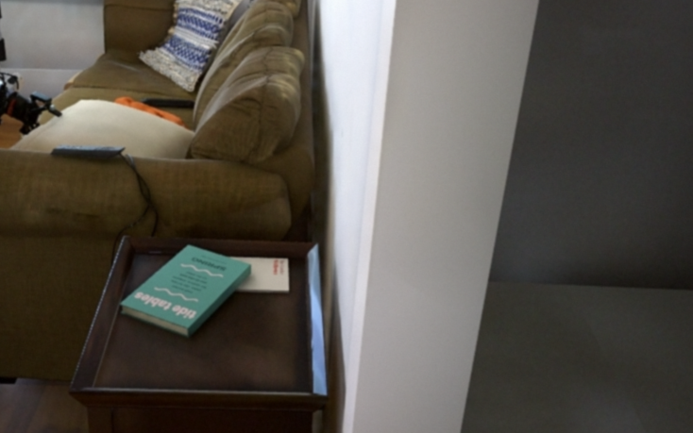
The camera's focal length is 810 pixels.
- pixel column 28, row 334 distance from viewpoint: 2.15 m
- the paper at column 276, row 268 distance from viewpoint: 1.71 m
- the teal book at column 183, row 300 distance from viewpoint: 1.55 m
- pixel column 90, row 286 distance from viewpoint: 2.08 m
- the couch back cushion at column 267, row 80 distance from viewpoint: 2.11 m
- the woven pillow at column 188, row 61 distance from viewpoint: 3.38 m
- camera range to the remote at column 109, row 152: 1.97 m
